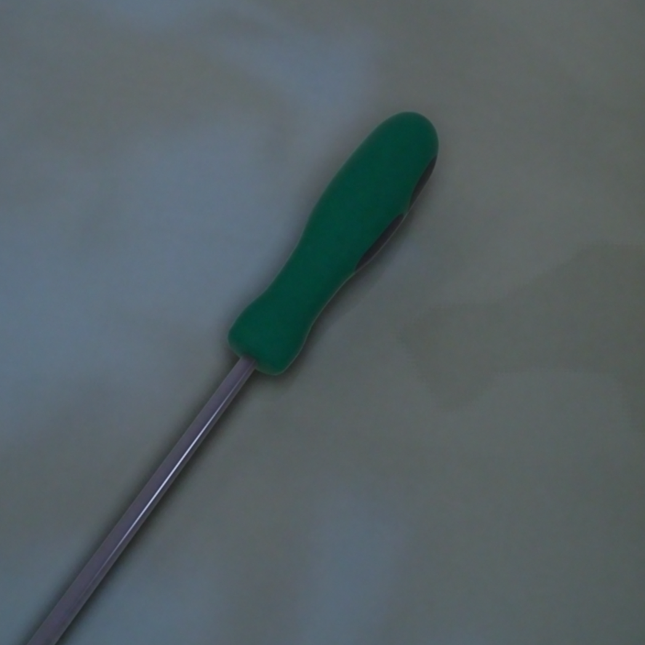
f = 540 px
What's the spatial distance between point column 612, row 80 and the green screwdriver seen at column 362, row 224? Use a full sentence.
The Euclidean distance from point column 612, row 80 to the green screwdriver seen at column 362, row 224 measures 174 mm.
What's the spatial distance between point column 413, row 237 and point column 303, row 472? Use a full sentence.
The Euclidean distance from point column 413, row 237 to point column 303, row 472 measures 92 mm.
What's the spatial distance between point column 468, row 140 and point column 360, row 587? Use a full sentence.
The Euclidean distance from point column 468, row 140 to point column 360, row 587 measures 172 mm.
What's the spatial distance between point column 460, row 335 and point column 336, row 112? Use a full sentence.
The Euclidean distance from point column 460, row 335 to point column 336, row 112 measures 105 mm.
